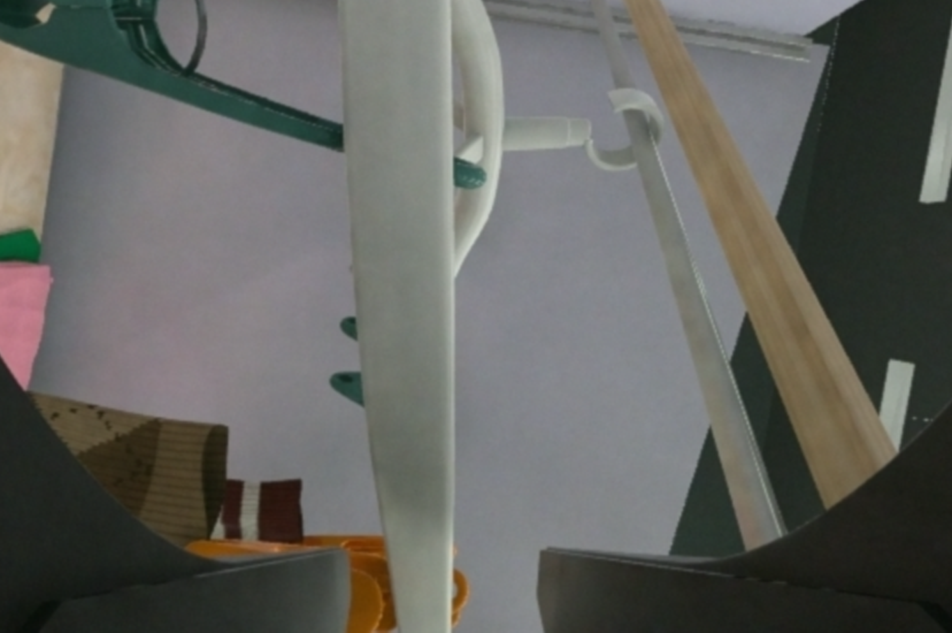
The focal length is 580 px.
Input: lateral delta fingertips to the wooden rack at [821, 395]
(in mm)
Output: 113 millimetres right
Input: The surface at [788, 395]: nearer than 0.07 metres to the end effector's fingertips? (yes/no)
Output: No
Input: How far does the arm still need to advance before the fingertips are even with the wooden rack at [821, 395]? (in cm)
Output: 6.4 centimetres
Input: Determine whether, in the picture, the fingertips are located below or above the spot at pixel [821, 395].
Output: Below
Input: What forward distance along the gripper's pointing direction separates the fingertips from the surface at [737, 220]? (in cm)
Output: 14.2 centimetres
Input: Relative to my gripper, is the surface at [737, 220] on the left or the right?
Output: Right
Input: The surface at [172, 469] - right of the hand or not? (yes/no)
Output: No
